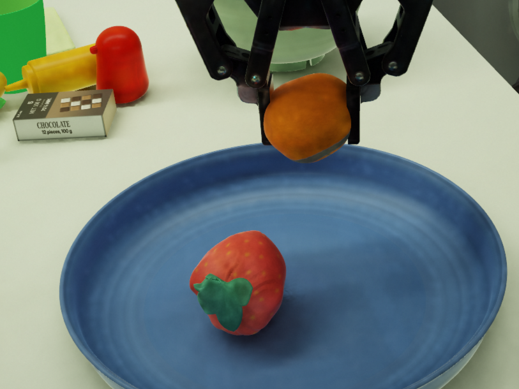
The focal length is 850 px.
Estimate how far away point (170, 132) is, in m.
0.69
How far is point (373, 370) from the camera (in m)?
0.44
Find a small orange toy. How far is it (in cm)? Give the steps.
Location: (308, 113)
Opposite edges: (263, 124), (349, 113)
Size in the image = sqrt((349 - 263)^2 + (124 - 113)^2) = 87 px
Actual size: about 4.8 cm
Depth = focal length * actual size / size in the image = 850 * 4.8 / 87 = 46.9 cm
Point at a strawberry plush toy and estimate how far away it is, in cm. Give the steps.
Location: (238, 293)
Opposite edges: (203, 310), (283, 257)
Size in the image = sqrt((283 - 203)^2 + (310 - 257)^2) = 96 px
Actual size: about 5.2 cm
Depth = focal length * actual size / size in the image = 850 * 5.2 / 96 = 46.0 cm
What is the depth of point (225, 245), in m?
0.46
